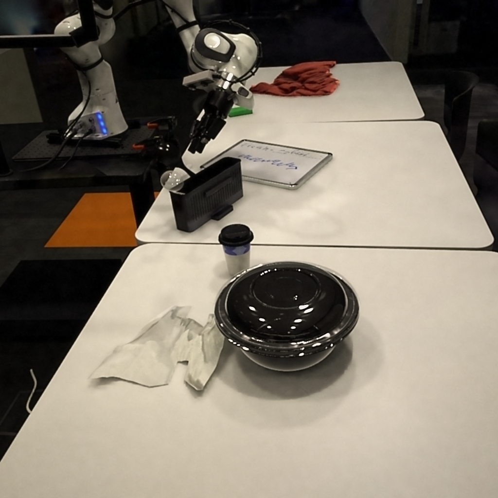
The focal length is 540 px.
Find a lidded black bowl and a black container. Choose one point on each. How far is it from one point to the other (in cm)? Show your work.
Lidded black bowl: pixel (284, 323), depth ≈ 90.0 cm
Black container: pixel (218, 175), depth ≈ 146.3 cm
Difference in the image plane ≈ 35.2 cm
Depth difference = 146.3 − 90.0 = 56.3 cm
Straight-line distance = √(difference in the image plane² + depth difference²) = √(35.2² + 56.3²) = 66.4 cm
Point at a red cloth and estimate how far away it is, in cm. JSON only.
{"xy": [315, 73], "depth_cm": 266.8}
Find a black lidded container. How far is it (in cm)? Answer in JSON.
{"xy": [312, 360], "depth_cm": 94.3}
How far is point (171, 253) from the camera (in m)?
1.35
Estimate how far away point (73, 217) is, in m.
3.16
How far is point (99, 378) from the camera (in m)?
1.00
